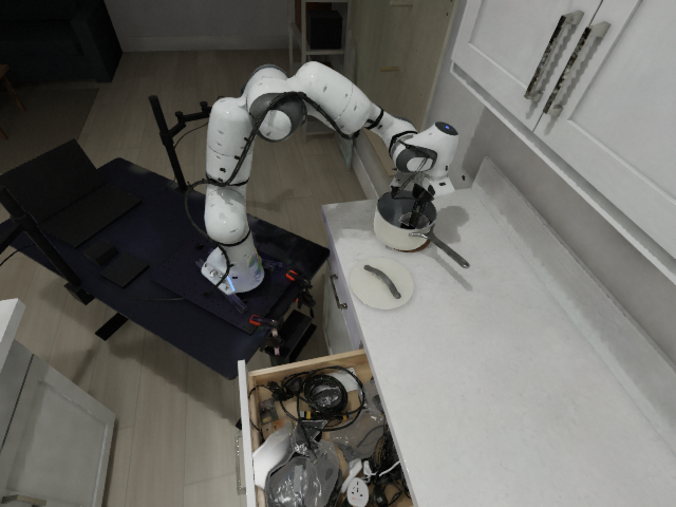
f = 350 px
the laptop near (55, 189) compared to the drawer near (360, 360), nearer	The drawer
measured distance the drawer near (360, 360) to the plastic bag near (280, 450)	347 mm
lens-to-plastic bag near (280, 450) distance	856 mm
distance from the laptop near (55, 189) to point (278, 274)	983 mm
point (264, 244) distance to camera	1388 mm
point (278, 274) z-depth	1281 mm
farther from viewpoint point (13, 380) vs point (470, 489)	Point (13, 380)
